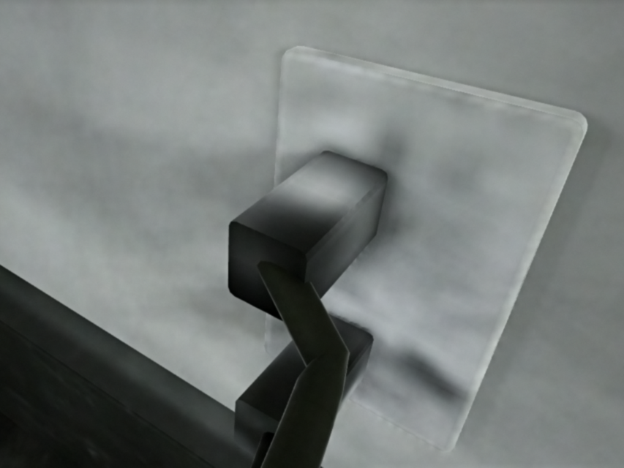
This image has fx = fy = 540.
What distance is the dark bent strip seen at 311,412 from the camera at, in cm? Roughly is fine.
The dark bent strip seen at 311,412 sits about 8 cm away.
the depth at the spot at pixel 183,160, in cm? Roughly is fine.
About 16 cm.
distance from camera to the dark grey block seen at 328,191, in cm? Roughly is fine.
The depth is 11 cm.
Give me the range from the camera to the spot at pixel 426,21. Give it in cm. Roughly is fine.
Around 11 cm.
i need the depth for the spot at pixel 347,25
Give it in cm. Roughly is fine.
Looks like 12 cm.
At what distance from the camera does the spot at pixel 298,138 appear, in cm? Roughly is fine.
Roughly 13 cm from the viewpoint.
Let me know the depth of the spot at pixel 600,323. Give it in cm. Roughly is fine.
Roughly 12 cm.
